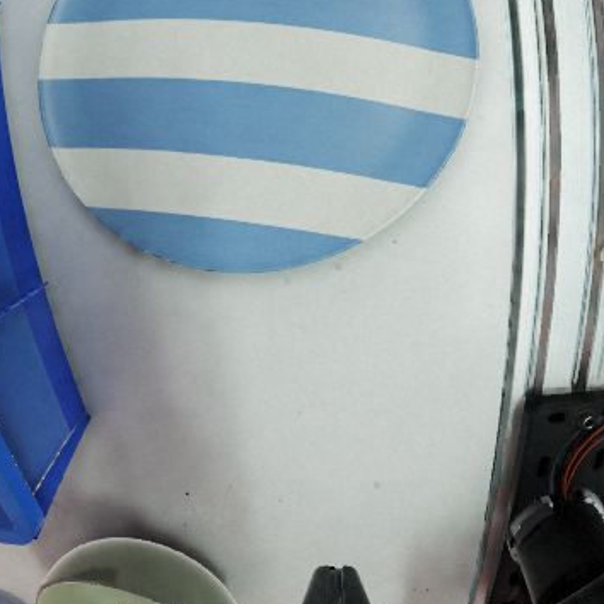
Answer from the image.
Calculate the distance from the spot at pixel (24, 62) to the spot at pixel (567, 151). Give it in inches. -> My estimate is 10.9 inches.
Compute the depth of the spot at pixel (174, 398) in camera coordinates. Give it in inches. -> It's 9.9 inches away.
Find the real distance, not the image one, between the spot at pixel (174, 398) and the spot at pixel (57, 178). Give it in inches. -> It comes to 5.4 inches.
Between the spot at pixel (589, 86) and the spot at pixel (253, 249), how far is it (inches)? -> ~7.3 inches
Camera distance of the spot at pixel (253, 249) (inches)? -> Its depth is about 8.4 inches.
